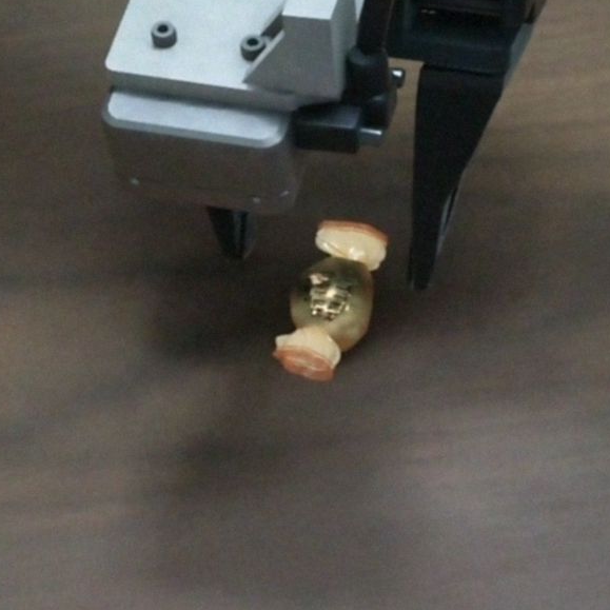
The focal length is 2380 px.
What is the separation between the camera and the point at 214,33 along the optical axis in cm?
51.6

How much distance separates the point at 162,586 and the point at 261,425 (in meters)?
0.06

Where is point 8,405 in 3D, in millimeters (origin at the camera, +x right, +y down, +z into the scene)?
(-77, 26, 619)

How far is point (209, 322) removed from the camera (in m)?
0.64

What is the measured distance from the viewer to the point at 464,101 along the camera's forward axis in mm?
561

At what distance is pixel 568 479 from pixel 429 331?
0.201 feet

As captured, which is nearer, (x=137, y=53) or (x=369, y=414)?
(x=137, y=53)

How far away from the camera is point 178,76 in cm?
50.9

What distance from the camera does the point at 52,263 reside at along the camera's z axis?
0.65m

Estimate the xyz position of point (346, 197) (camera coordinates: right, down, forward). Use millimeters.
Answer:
(11, -30, 666)

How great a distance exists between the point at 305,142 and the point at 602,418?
0.451 feet

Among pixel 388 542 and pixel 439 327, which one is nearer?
pixel 388 542

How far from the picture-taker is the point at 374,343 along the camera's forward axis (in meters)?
0.63

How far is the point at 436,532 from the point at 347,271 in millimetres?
77

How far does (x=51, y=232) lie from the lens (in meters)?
0.66

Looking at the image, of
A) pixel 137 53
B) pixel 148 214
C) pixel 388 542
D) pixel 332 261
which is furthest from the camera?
pixel 148 214

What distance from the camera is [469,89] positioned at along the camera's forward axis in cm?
55.8
